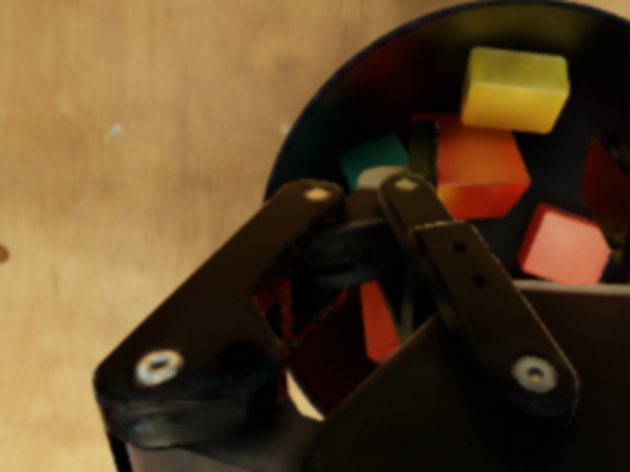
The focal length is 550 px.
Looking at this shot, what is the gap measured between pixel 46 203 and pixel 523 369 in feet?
0.81

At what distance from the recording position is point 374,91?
20.4 cm

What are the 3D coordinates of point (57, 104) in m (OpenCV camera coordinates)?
(-0.104, -0.058, 0.259)

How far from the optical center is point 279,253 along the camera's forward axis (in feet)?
0.33

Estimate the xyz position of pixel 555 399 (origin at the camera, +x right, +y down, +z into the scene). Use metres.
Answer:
(0.030, 0.020, 0.066)

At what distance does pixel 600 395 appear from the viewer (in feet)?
0.24

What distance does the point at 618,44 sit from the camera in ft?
0.53

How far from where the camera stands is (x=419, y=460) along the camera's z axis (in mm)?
69

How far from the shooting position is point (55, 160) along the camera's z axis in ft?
0.88

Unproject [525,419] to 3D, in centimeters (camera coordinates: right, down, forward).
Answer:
(2.6, 2.2, 6.6)

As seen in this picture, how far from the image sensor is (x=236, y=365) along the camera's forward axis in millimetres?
85

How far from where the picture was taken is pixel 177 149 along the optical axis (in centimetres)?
25.6

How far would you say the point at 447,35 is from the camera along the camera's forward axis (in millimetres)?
180

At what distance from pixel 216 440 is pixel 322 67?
182 mm
